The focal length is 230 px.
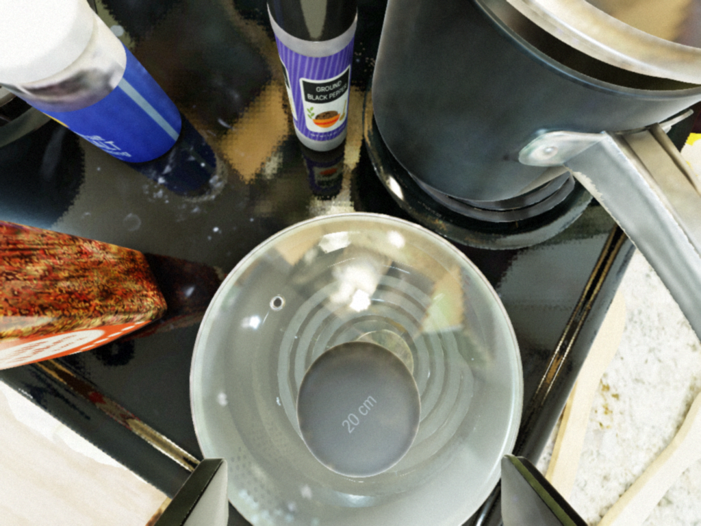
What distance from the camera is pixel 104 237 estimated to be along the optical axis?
17.8cm

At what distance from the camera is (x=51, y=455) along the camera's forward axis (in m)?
0.920

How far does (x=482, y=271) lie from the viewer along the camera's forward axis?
0.197 meters

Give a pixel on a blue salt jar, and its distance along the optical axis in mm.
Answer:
(136, 127), 160 mm

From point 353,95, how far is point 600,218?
10.02 inches

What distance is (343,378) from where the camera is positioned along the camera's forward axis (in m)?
0.095

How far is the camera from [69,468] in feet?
3.013

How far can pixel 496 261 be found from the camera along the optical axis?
19.9 centimetres

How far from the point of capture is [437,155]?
5.85 inches

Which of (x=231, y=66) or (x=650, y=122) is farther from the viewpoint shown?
(x=231, y=66)

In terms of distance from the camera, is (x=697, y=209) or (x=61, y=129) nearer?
(x=697, y=209)

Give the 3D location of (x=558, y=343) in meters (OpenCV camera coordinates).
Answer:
(0.176, 0.068, 0.194)

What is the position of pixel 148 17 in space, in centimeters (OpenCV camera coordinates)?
(-18.0, -21.9, 20.4)

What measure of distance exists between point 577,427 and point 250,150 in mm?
413

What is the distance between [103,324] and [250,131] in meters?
0.171

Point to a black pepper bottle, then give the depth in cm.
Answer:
(317,90), 13.9 cm

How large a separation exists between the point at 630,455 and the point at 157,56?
0.605 m

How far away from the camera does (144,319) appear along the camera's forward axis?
154mm

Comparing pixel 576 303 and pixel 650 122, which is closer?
pixel 650 122
